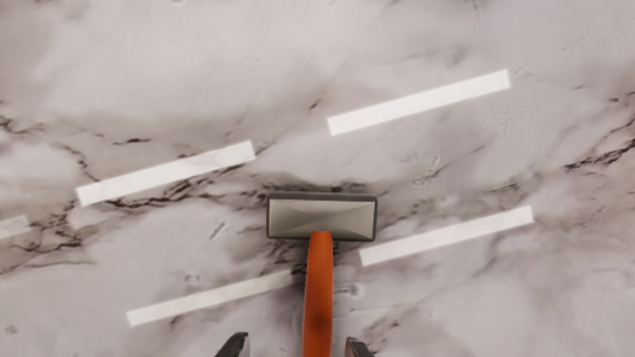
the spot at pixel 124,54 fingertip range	4.6 in
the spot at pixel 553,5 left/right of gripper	right
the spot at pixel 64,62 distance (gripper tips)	5.0 in
